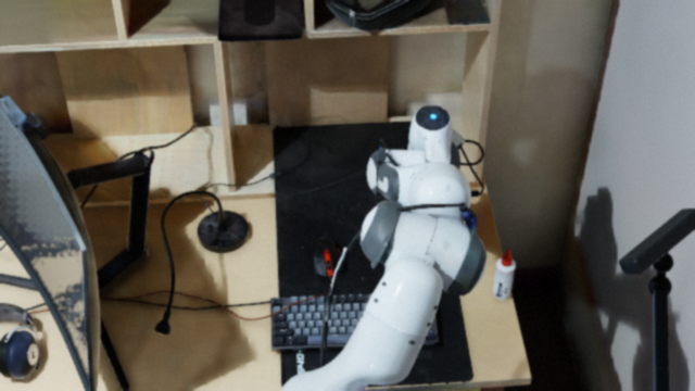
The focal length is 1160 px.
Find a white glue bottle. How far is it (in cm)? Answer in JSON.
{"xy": [506, 278], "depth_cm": 252.0}
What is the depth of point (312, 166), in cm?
284.0
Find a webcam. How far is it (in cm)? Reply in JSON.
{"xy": [30, 122], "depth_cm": 218.1}
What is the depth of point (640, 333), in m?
2.748
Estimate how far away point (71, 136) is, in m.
2.927
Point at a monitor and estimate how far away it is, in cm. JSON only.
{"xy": [28, 171], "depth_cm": 220.5}
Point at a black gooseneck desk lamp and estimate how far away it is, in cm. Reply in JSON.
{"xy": [212, 238], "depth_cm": 267.4}
